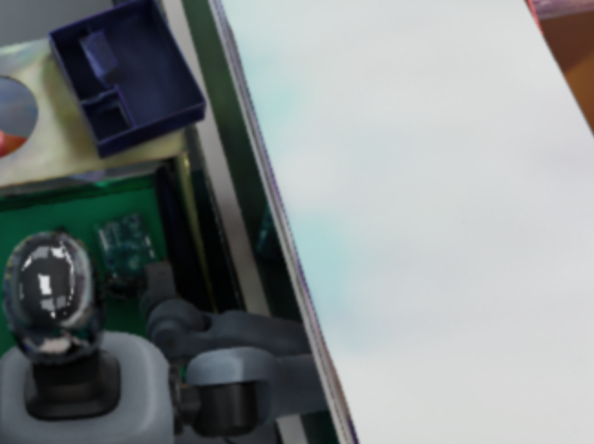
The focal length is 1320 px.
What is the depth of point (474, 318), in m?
1.807
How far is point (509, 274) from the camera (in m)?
1.847
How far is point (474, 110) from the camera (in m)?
2.039
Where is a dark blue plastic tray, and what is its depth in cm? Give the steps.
Location: (119, 70)
Endpoints: (73, 100), (180, 50)
Size in the image = √((180 − 73)² + (100 − 50)²) = 118 px
Physical size ≈ 20.2 cm
Distance from the camera = focal length × physical size / size in the image = 1320 × 20.2 / 118 = 226.0 cm
